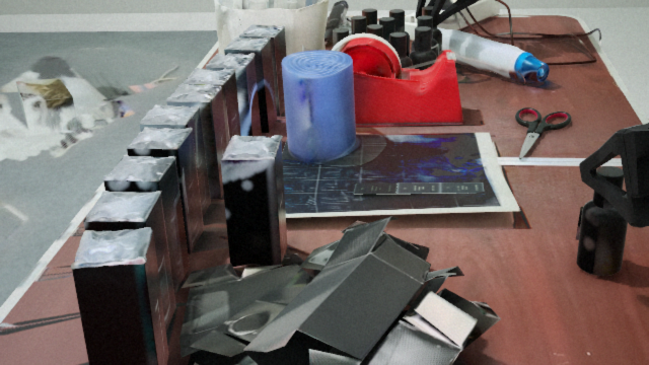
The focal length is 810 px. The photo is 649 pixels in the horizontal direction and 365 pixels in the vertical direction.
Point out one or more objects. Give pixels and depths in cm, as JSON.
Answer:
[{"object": "white cylinder", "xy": [463, 48], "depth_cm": 113.1}, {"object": "flat carton", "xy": [434, 324], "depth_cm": 52.8}, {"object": "black box", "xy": [250, 174], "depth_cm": 64.3}, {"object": "blue cylinder", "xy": [320, 110], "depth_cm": 84.7}, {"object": "dark rectangular sheet", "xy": [423, 154], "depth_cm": 87.9}]

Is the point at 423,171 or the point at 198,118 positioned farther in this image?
the point at 423,171

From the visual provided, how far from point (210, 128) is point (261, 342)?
1.031 ft

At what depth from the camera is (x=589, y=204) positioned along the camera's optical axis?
0.646 m

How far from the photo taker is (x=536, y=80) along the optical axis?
105.1cm

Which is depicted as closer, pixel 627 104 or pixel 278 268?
pixel 278 268

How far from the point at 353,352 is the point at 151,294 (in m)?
0.137

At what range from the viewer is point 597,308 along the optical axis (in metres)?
0.616

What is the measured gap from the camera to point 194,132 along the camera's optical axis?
2.424 ft

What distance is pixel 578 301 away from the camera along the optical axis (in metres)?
0.626

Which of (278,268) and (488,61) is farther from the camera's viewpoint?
(488,61)

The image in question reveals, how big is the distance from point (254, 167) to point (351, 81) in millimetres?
271

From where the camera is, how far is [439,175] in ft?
2.722

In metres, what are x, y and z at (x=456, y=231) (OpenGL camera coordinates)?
(0.119, -0.044, -0.730)

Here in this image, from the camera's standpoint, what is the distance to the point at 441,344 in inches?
20.41

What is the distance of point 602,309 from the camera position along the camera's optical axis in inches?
24.20

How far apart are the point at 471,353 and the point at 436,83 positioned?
1.432ft

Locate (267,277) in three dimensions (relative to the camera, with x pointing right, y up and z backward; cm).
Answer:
(-4.5, -7.4, -63.8)
